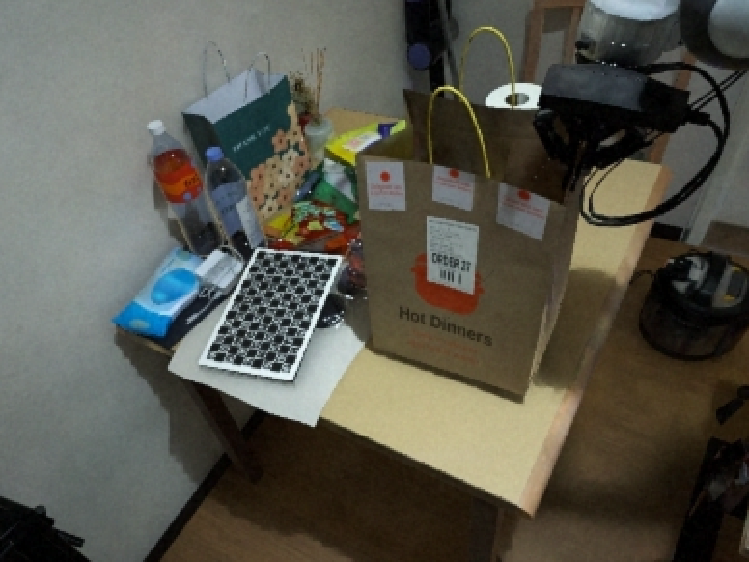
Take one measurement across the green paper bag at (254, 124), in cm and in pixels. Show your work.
Physical size ≈ 23.8 cm
Edges: (193, 142), (296, 113)
Size in the image = √((296 - 193)² + (142 - 113)²) = 107 px
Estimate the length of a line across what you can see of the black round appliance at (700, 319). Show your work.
Physical size ≈ 34.2 cm
Edges: (687, 251), (708, 359)
Size in the image = √((708 - 687)² + (359 - 251)²) = 110 px
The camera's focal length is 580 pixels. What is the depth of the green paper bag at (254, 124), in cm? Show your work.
Depth = focal length · physical size / size in the image = 580 · 23.8 / 107 = 129.0 cm
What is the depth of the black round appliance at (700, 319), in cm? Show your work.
Depth = focal length · physical size / size in the image = 580 · 34.2 / 110 = 180.3 cm
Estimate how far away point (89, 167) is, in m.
1.09
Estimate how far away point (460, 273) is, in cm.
84.2
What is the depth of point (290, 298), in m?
1.15
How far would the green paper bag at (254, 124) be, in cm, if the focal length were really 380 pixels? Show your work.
Depth = focal length · physical size / size in the image = 380 · 23.8 / 107 = 84.5 cm
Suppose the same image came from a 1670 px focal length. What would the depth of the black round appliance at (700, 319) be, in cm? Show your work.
Depth = focal length · physical size / size in the image = 1670 · 34.2 / 110 = 519.2 cm
